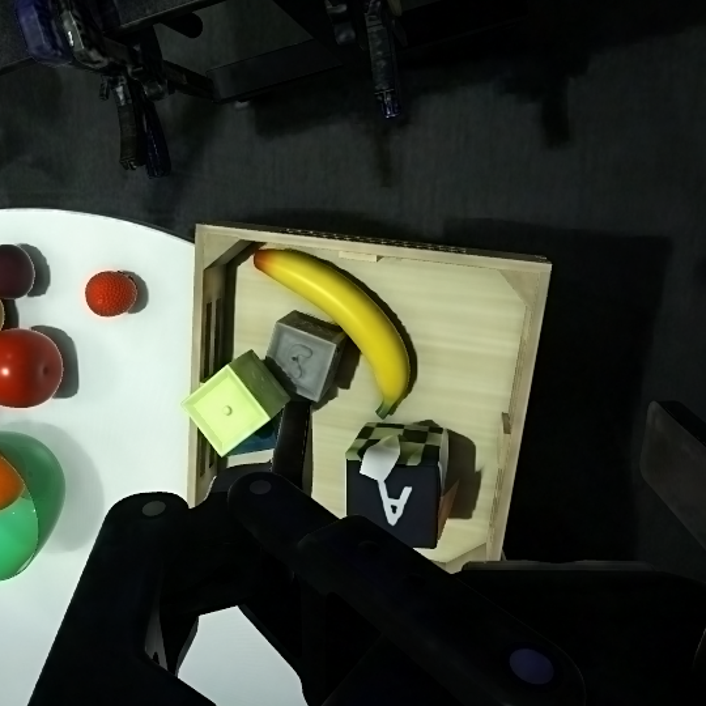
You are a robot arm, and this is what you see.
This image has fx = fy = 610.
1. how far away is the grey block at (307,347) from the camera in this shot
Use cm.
50 cm.
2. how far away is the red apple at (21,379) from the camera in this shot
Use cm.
55 cm.
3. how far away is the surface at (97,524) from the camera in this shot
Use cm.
66 cm.
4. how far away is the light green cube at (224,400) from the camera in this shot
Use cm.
47 cm.
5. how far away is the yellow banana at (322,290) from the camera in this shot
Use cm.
50 cm.
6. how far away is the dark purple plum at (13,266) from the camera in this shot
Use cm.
56 cm.
